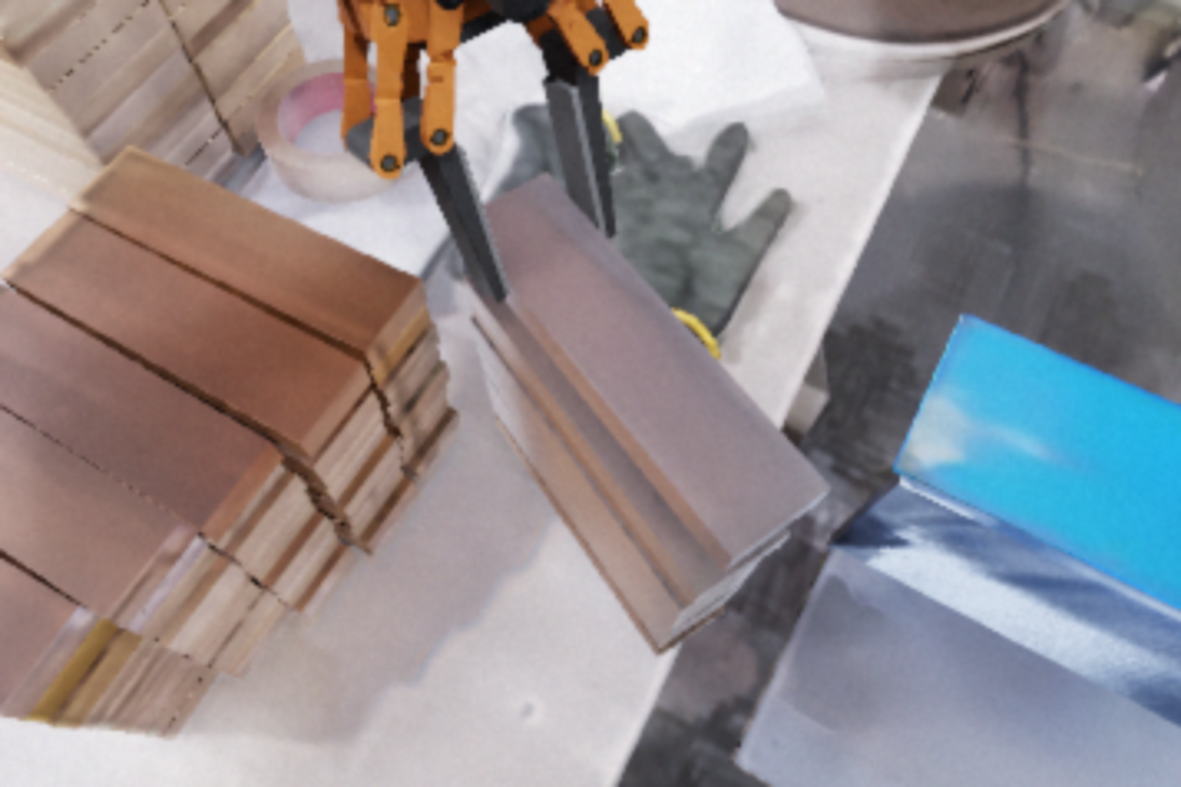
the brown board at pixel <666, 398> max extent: 0.175 m
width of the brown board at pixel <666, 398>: 0.047 m
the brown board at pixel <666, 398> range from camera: 0.282 m
